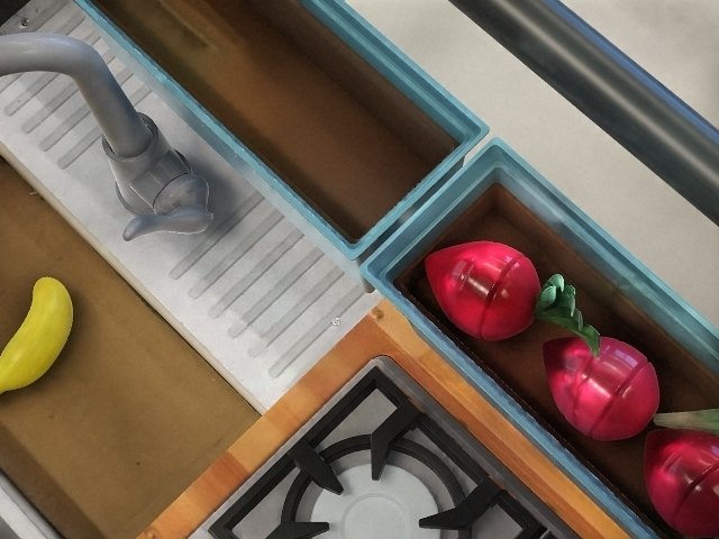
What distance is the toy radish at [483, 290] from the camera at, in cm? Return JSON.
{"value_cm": 75.5}
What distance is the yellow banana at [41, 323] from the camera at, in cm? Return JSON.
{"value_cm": 100.6}
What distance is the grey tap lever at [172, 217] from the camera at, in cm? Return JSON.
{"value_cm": 88.8}
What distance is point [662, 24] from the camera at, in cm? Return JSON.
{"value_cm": 160.9}
